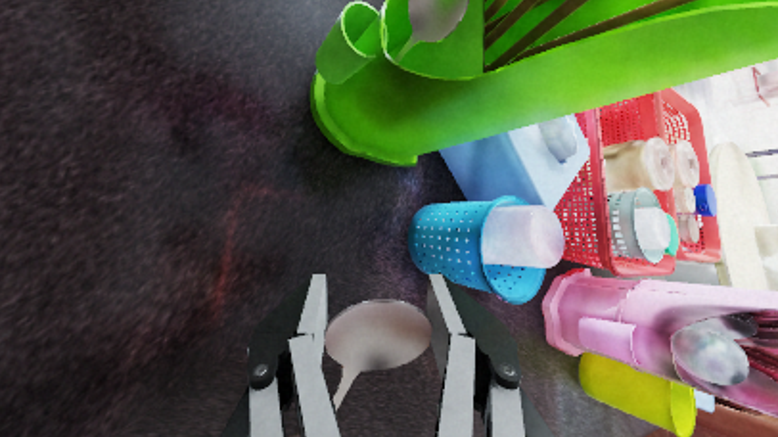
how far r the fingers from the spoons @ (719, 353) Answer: ~39.2 centimetres
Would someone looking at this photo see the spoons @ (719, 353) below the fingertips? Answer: Yes
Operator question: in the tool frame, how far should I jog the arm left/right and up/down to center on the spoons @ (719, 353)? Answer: 34.6 centimetres right and 15.1 centimetres down
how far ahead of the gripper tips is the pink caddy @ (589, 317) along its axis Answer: ~19.4 centimetres
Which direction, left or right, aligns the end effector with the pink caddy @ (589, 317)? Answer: Right
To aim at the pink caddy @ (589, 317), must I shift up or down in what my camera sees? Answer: Down
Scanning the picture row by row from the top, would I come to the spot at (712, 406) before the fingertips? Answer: No
